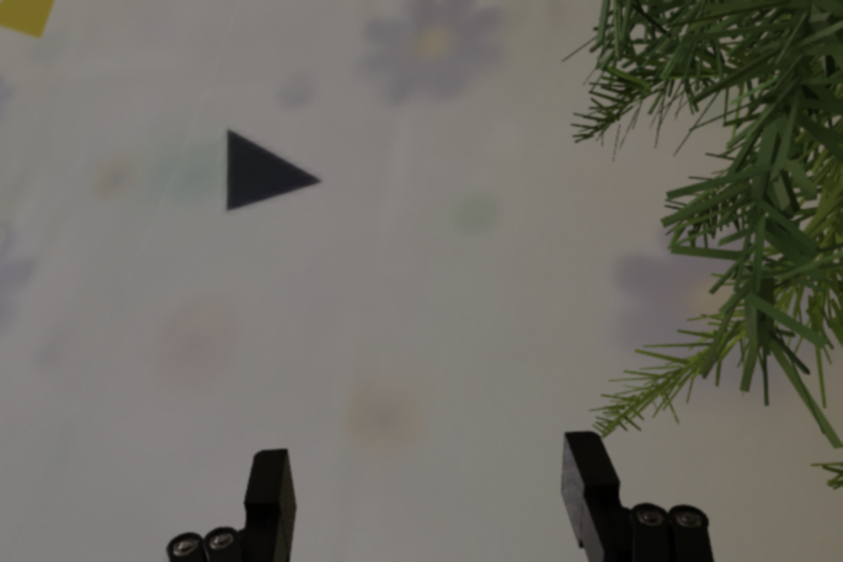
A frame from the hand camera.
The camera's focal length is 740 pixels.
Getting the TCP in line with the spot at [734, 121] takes 6.0 cm right and 8.1 cm up.
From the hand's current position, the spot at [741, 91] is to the right.
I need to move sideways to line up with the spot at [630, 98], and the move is 4.3 cm right.
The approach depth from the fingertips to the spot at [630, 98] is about 2.5 cm.
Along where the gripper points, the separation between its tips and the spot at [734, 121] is 1.3 cm.
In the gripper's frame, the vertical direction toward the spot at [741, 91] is up.
